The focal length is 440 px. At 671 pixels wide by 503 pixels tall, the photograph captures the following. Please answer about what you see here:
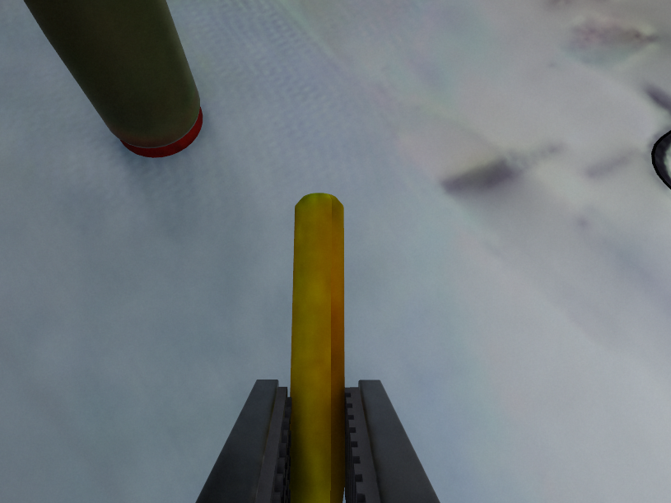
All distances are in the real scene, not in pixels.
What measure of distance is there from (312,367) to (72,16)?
0.115 meters

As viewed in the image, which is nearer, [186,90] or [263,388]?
[263,388]

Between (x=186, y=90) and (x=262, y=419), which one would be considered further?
(x=186, y=90)

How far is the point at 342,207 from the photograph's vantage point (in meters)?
0.102

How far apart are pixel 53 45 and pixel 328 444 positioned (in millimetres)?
141

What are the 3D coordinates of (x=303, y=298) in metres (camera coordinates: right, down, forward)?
(-0.007, 0.010, 0.094)

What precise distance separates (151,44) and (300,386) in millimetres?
117

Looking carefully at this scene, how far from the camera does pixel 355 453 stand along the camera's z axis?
70mm

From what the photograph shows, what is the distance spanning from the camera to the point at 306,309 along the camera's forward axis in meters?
0.093

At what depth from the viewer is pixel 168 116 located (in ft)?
0.541

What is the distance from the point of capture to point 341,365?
0.092 metres

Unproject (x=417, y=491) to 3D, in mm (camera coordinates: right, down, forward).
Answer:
(11, 33, 60)

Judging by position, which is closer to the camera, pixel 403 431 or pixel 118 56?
pixel 403 431

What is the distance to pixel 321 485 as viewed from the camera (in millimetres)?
83

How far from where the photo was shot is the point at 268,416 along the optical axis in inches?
3.09

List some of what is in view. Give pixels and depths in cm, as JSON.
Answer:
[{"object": "yellow rod", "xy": [314, 481], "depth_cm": 8.3}]

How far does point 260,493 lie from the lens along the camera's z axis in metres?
0.060

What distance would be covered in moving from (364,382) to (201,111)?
5.82 inches
